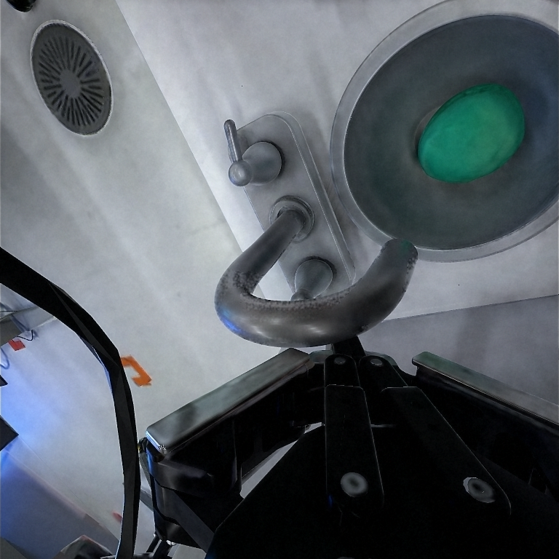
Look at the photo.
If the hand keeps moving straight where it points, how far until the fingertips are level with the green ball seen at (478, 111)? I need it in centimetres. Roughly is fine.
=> 8 centimetres
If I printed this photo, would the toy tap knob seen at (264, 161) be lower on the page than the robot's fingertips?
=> nope
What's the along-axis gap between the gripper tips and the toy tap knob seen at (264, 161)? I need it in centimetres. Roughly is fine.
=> 8 centimetres
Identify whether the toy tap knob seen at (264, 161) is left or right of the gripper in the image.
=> left
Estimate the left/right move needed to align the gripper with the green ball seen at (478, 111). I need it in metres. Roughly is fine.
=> 0.10 metres to the right
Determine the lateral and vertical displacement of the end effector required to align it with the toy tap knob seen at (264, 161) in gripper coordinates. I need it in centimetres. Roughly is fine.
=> 4 centimetres to the left / 9 centimetres up
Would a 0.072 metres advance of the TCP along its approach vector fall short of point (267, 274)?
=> yep
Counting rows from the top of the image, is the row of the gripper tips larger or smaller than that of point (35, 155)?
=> larger
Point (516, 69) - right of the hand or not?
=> yep
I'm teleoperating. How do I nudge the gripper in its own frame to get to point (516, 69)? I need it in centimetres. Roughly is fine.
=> 13 centimetres to the right / 15 centimetres up / 10 centimetres forward
